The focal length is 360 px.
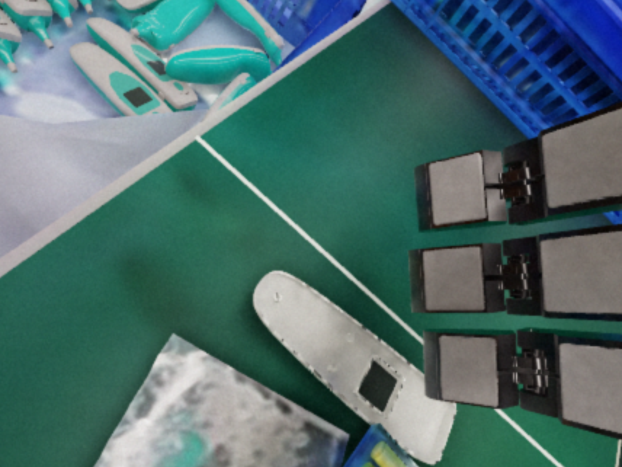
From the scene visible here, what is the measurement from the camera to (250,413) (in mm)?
154

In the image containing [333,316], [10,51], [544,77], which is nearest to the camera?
[333,316]

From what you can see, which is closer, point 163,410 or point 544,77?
point 163,410

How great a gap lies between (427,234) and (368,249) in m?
0.054

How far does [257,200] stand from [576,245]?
149 mm

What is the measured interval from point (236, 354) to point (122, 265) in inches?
2.67

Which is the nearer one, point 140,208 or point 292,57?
point 140,208

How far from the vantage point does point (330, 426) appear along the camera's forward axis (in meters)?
0.167

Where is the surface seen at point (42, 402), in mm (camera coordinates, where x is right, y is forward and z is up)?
(-105, 129, -66)

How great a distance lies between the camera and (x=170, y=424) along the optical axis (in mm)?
139

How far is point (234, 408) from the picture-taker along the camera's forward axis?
15.2 centimetres

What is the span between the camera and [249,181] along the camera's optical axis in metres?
0.212

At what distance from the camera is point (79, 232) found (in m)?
0.161

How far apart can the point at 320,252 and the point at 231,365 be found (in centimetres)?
8.3

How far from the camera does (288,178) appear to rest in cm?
22.5

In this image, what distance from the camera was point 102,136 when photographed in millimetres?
338

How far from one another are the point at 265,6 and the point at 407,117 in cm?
69.7

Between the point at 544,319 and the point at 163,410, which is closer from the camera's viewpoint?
the point at 163,410

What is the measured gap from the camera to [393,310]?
21.7 centimetres

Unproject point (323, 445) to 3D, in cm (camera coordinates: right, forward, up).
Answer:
(0.6, 16.1, -10.2)

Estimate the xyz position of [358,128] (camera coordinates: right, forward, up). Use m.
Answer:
(0.033, 0.270, 0.074)

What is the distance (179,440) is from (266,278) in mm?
80

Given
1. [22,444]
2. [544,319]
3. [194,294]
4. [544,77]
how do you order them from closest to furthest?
[22,444] < [194,294] < [544,319] < [544,77]
